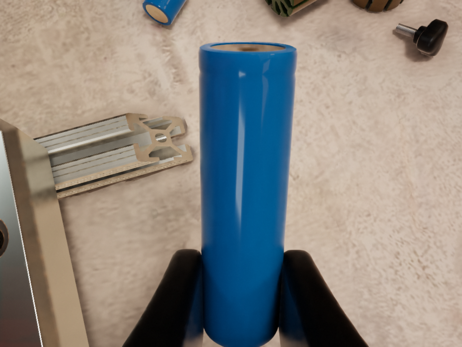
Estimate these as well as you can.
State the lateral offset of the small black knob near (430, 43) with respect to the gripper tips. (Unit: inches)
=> Right 4.1 inches
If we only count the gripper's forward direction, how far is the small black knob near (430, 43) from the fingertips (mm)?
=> 156 millimeters
